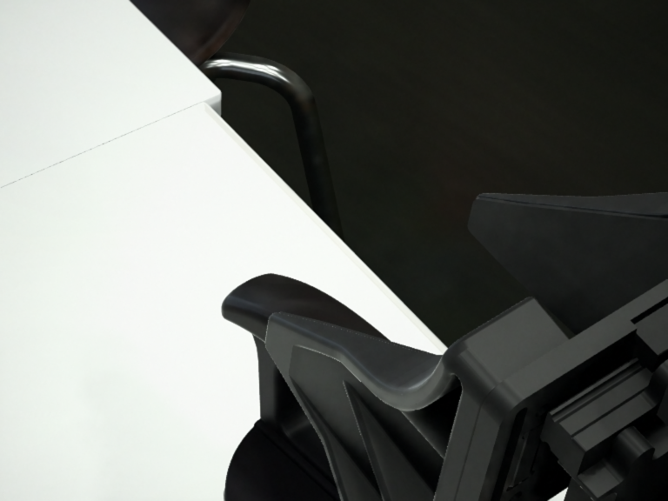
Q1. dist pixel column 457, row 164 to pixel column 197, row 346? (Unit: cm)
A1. approx. 118.5 cm

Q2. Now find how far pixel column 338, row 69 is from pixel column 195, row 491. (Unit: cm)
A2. approx. 133.3 cm

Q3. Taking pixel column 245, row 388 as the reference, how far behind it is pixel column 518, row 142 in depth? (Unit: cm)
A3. approx. 120.8 cm

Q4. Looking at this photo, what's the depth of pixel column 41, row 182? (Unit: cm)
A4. approx. 106.0 cm

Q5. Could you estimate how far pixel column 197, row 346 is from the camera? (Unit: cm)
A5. approx. 99.5 cm

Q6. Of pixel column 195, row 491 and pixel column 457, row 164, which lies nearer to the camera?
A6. pixel column 195, row 491

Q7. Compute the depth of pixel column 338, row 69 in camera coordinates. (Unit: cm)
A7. approx. 225.1 cm

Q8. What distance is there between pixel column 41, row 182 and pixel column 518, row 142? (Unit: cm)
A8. approx. 116.3 cm

